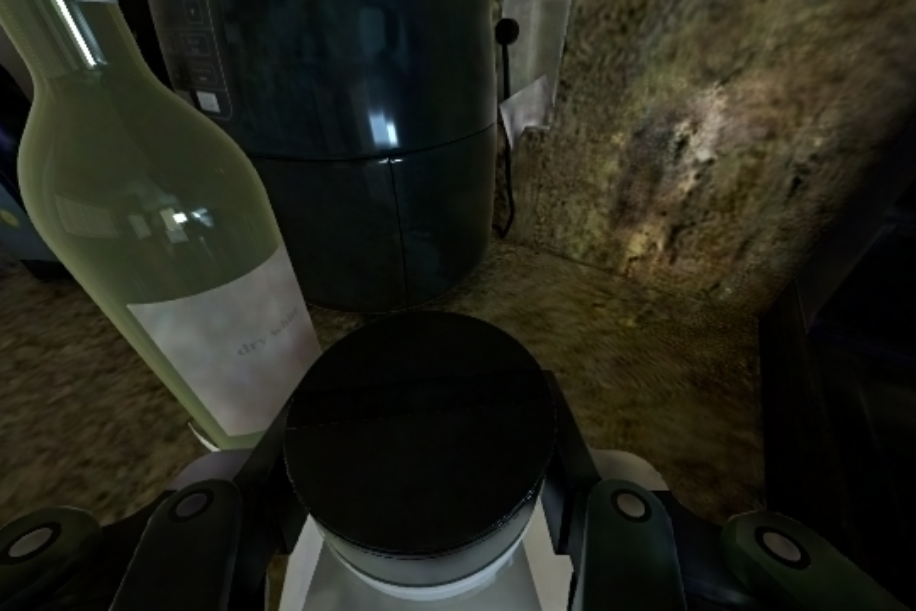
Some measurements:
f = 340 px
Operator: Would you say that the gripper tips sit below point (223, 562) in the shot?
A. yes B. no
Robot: B.
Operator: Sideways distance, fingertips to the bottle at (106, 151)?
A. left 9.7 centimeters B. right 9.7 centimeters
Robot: A.
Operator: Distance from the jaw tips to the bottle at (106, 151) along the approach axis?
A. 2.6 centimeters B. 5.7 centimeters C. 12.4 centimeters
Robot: A.
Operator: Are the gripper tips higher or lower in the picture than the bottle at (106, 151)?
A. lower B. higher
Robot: A.
